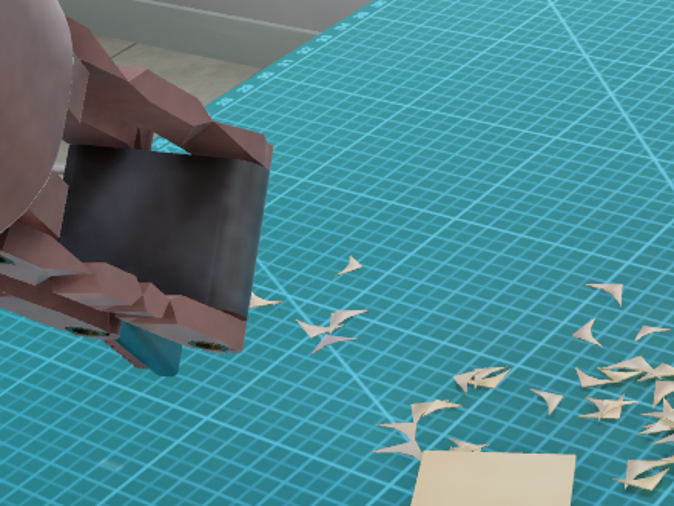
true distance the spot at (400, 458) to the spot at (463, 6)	24.6 cm.
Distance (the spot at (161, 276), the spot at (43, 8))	6.6 cm.
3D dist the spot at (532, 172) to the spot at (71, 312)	26.1 cm.
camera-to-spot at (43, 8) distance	20.1 cm.
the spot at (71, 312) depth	25.4 cm.
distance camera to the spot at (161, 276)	25.9 cm.
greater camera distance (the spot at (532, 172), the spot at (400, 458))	The spot at (532, 172).
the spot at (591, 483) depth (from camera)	37.8 cm.
